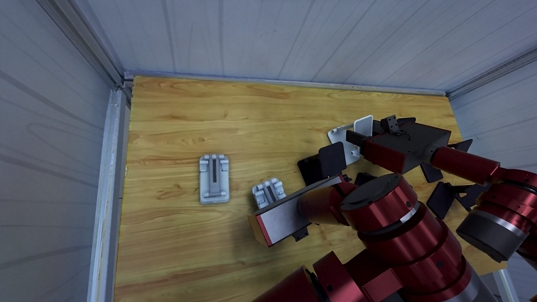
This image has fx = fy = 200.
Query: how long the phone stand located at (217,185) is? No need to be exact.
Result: 11 cm.
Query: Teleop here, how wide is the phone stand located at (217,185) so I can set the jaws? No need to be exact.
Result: 7 cm.
